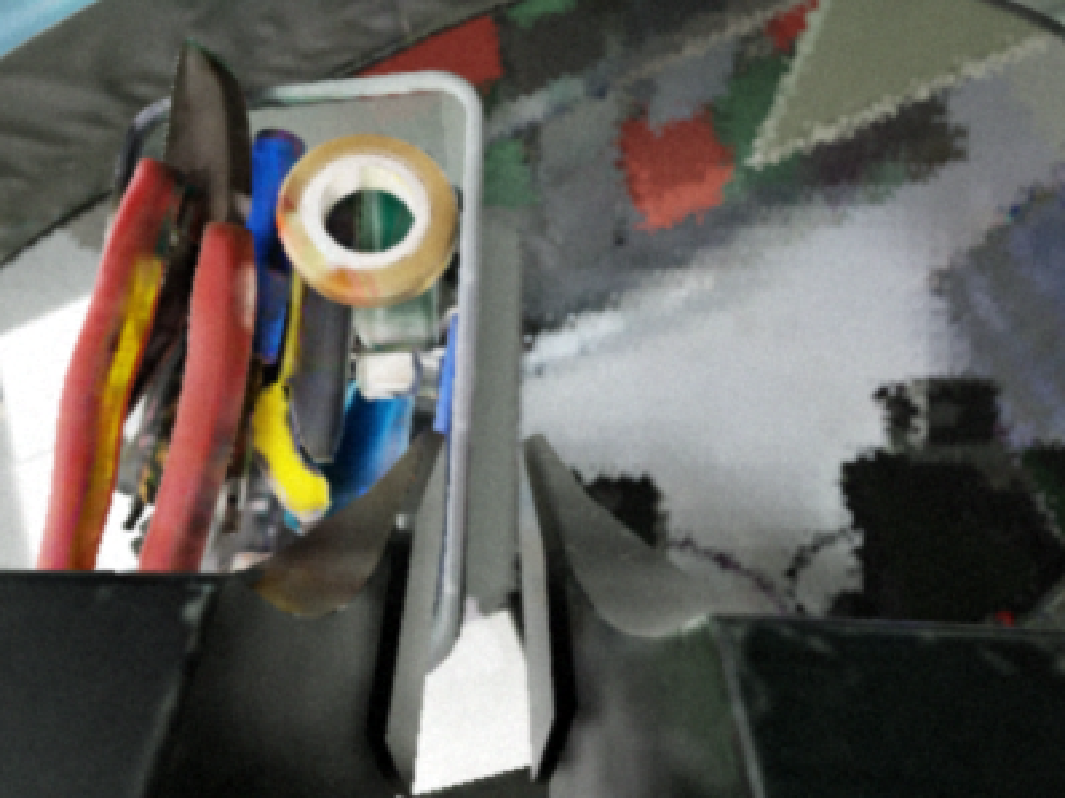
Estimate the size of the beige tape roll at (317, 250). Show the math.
Real size ≈ 4.9 cm
Edges: (278, 220), (457, 220)
Size in the image = 457 − 278 = 179 px
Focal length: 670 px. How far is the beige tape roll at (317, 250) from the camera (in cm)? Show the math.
Distance = focal length × real size ÷ size in the image = 670 × 4.9 ÷ 179 = 18.3 cm
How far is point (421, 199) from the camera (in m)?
0.189
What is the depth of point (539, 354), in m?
0.220
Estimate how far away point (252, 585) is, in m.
0.071
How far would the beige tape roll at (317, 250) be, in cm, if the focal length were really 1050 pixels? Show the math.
Distance = focal length × real size ÷ size in the image = 1050 × 4.9 ÷ 179 = 28.7 cm
